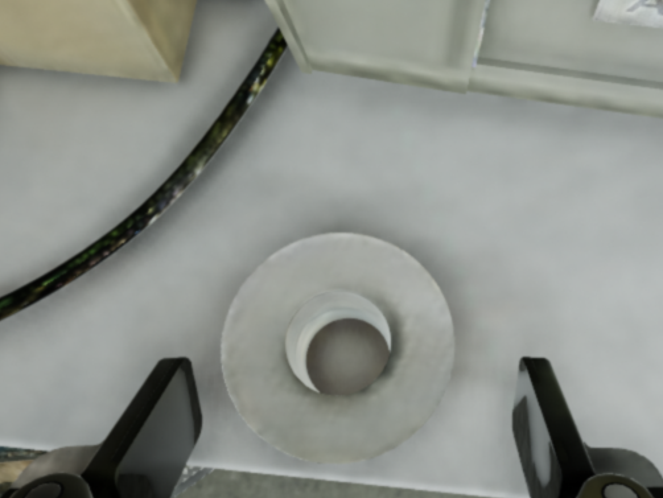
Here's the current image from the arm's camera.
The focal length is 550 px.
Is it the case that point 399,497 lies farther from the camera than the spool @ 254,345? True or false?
true
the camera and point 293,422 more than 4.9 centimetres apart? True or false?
true
